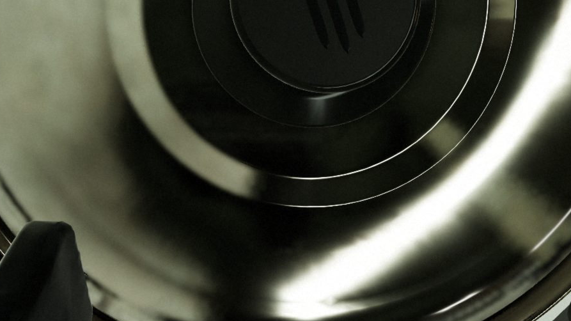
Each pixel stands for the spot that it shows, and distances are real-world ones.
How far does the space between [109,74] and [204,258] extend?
0.051 metres

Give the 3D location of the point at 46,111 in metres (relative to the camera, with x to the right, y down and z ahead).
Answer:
(-0.058, -0.012, 0.183)

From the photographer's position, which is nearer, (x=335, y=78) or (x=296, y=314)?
(x=335, y=78)

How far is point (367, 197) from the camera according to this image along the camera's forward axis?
185 millimetres

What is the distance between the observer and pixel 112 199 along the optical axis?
18.6 centimetres

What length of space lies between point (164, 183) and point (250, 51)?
5.1 centimetres

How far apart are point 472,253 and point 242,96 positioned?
71 millimetres

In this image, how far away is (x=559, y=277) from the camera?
23.2cm

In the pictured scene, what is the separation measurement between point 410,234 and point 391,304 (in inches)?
0.79

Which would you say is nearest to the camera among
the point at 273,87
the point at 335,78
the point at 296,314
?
the point at 335,78

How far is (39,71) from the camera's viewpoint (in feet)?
0.593

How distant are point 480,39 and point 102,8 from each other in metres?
0.088

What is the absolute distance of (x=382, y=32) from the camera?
0.145m

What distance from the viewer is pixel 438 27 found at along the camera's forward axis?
0.579 ft

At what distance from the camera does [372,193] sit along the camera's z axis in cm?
18.5

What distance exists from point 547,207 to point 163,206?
0.096 m

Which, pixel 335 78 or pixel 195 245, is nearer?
pixel 335 78

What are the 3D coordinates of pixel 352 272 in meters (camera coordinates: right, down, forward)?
(0.017, 0.028, 0.191)

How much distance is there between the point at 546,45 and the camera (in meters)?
0.183

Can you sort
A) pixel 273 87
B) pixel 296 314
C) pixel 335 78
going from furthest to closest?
pixel 296 314
pixel 273 87
pixel 335 78

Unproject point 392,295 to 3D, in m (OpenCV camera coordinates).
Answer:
(0.027, 0.034, 0.195)

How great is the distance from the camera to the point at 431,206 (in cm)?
18.7

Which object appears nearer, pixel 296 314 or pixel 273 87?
pixel 273 87
